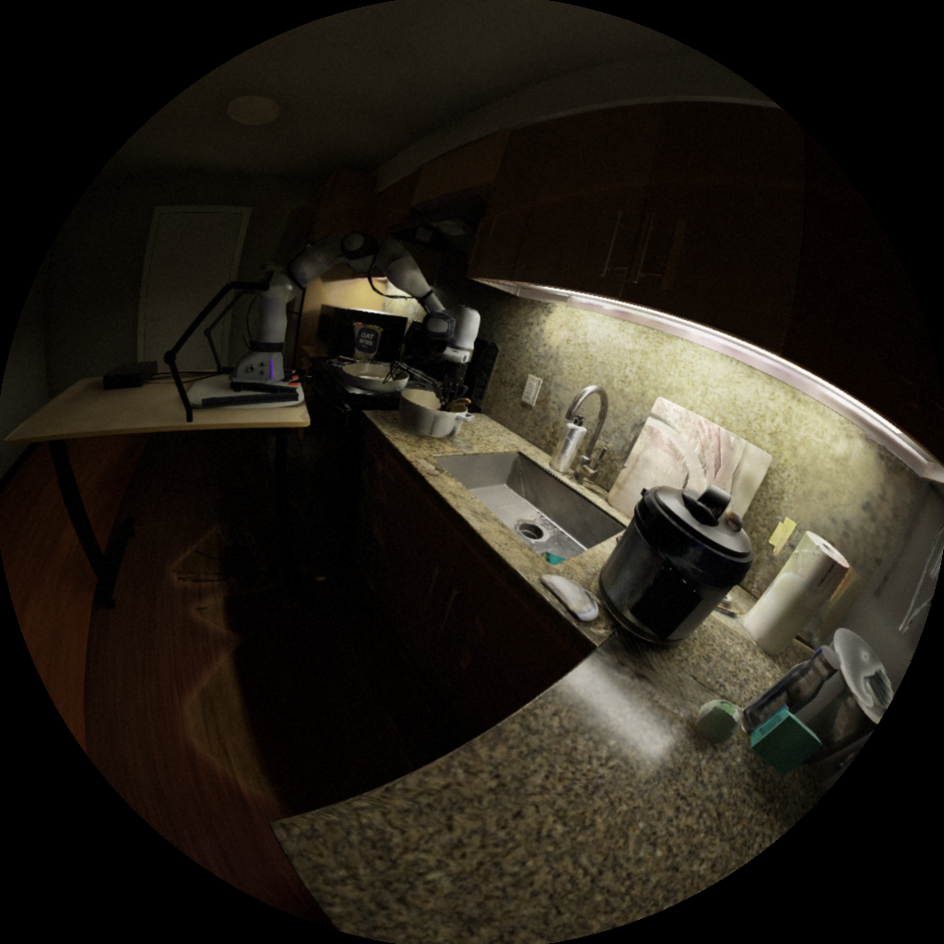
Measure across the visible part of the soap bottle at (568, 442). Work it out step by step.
Actual size ≈ 21.4 cm
Edges: (556, 471), (581, 415)
Size in the image = √((581 − 556)² + (471 − 415)²) = 61 px
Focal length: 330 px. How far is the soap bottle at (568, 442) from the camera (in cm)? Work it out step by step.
Distance from the camera = focal length × actual size / size in the image = 330 × 21.4 / 61 = 115.8 cm
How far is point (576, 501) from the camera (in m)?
1.042
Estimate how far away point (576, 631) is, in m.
0.510
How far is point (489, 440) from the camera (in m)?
1.249
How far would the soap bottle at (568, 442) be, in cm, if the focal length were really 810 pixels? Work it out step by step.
Distance from the camera = focal length × actual size / size in the image = 810 × 21.4 / 61 = 284.2 cm
